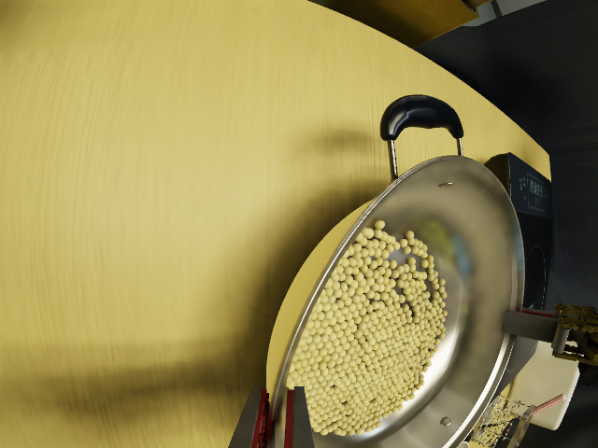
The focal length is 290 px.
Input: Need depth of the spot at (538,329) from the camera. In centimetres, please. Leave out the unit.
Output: 19.4
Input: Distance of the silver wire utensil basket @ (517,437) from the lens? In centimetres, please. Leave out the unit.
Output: 28.4
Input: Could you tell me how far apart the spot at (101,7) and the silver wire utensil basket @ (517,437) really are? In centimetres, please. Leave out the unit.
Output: 73.8
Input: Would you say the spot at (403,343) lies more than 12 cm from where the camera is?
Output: yep
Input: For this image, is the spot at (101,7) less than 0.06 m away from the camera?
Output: nope
